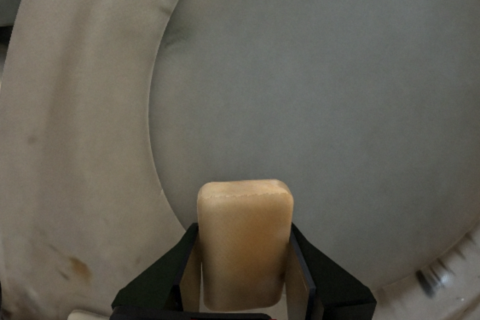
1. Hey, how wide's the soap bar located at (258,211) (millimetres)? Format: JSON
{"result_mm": 47}
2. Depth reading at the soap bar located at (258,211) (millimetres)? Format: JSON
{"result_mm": 143}
